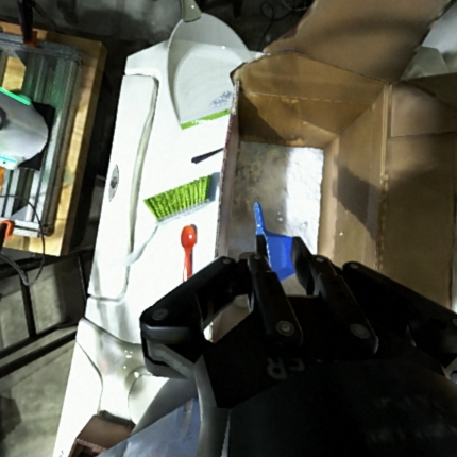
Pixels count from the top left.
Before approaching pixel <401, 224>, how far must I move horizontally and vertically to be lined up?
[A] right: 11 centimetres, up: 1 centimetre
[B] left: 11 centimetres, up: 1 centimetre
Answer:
A
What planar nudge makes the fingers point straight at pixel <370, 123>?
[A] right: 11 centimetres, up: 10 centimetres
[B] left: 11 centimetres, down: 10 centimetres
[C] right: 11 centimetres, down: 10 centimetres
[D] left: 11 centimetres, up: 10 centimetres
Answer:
A
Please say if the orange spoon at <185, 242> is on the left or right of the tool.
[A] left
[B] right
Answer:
A
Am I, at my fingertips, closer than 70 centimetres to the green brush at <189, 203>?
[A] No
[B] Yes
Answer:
B
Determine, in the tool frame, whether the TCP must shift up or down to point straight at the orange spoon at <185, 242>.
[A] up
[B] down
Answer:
B
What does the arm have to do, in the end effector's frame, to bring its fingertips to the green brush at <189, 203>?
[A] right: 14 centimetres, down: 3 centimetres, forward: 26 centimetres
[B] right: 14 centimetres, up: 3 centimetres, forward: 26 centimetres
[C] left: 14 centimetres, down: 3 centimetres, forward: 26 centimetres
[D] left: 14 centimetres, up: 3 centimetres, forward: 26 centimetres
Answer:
C
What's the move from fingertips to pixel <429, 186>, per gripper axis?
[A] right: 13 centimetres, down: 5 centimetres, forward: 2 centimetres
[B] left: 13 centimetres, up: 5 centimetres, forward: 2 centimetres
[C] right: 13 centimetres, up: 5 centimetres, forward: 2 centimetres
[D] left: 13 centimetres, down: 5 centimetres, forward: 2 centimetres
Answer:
C
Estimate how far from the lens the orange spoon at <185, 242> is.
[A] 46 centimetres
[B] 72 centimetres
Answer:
A
